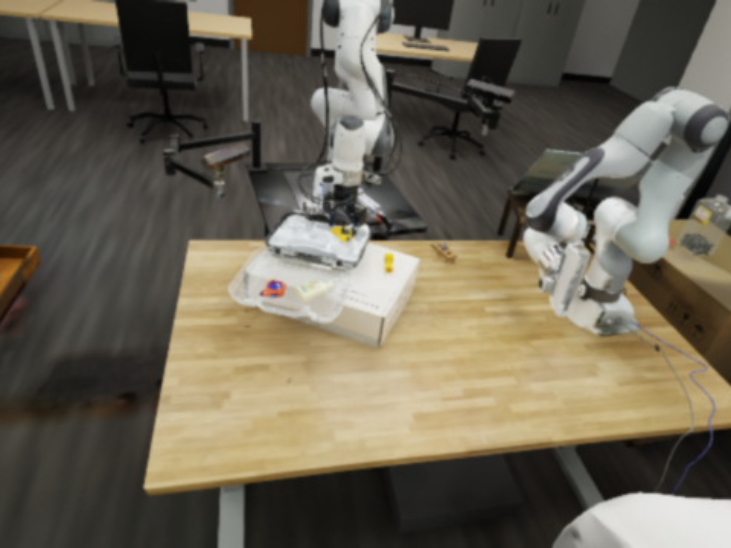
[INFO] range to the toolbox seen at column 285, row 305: 1.28 m.
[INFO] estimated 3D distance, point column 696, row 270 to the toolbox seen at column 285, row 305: 1.58 m.
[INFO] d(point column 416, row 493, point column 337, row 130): 1.23 m.
